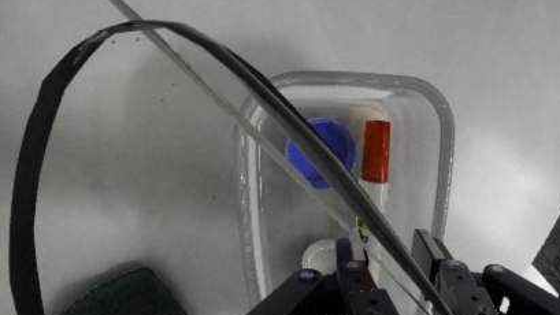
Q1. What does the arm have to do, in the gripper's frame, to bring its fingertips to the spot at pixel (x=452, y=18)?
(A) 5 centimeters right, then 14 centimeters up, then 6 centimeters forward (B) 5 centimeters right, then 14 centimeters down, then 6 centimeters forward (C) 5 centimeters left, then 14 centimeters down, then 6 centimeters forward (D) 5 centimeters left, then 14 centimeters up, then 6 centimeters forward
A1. (A) 5 centimeters right, then 14 centimeters up, then 6 centimeters forward

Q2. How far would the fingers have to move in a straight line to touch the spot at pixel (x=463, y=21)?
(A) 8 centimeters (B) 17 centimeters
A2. (B) 17 centimeters

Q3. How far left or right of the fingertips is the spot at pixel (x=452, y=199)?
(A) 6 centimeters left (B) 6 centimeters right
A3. (B) 6 centimeters right

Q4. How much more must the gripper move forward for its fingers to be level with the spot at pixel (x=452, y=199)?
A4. 7 centimeters

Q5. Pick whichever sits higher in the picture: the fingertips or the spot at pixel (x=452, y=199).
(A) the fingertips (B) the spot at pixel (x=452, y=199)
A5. (B) the spot at pixel (x=452, y=199)

